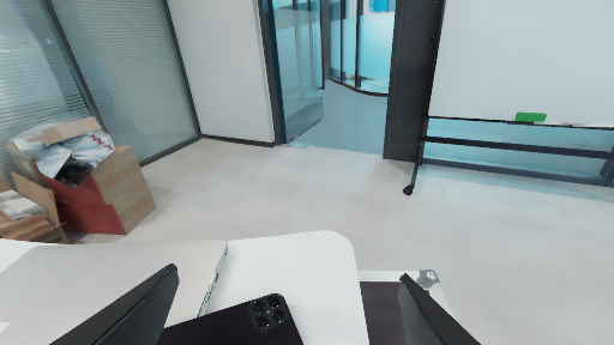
The distance between the lens and the surface at (455, 331) is 3 in.
The direct distance between the surface at (133, 292) and the surface at (455, 331) works out to 4 in.
The camera sees the surface at (372, 302) at a depth of 21 in.
Given the surface at (422, 297) and the surface at (377, 308), the farther one from the lens is the surface at (377, 308).
Looking through the camera, the surface at (133, 292) is about 3 in away.
Of the pair the surface at (59, 327) and the surface at (142, 315), the one farther out is the surface at (59, 327).
